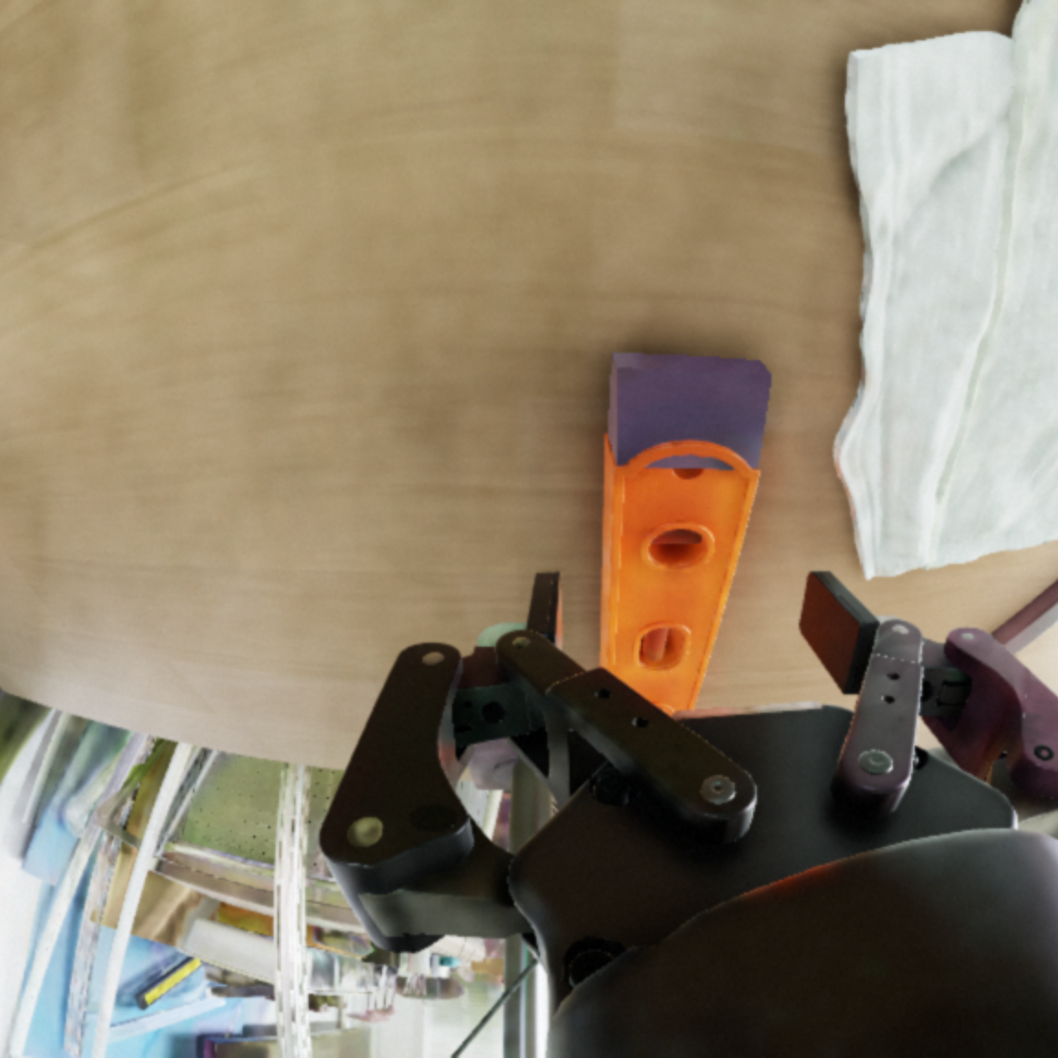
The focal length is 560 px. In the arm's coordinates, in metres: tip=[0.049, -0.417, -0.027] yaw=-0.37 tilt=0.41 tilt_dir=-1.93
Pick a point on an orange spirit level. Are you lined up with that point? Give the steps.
Orange spirit level: at (673, 566)
Going straight down, the gripper lands at: (670, 523)
Offset right in the image ≈ 0.000 m
Offset up in the image ≈ -0.004 m
Image right, in the arm's axes = (cos(yaw), sin(yaw)) = (cos(-0.37), sin(-0.37)) = (0.932, -0.362)
Image up, in the arm's axes = (-sin(yaw), cos(yaw)) = (0.362, 0.932)
Move = offset right * image right + offset up * image up = 0.000 * (0.932, -0.362) + (-0.004) * (0.362, 0.932) = (-0.001, -0.004) m
New position = tip + move = (0.049, -0.417) + (-0.001, -0.004) = (0.048, -0.421) m
Distance to move = sqrt((-0.001)^2 + (-0.004)^2) = 0.004 m
Lined up (within 0.02 m)? 0.004 < 0.02, so yes
